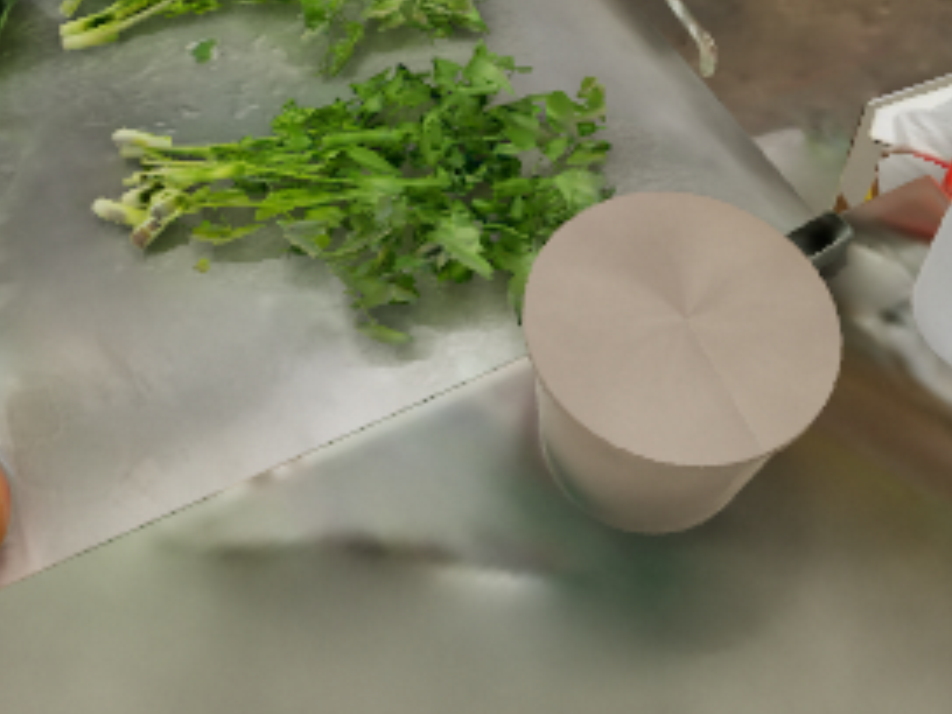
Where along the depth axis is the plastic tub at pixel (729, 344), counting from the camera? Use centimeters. 37.5 centimeters.
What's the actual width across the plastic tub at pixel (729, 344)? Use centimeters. I'd put it at 10.6 centimeters.
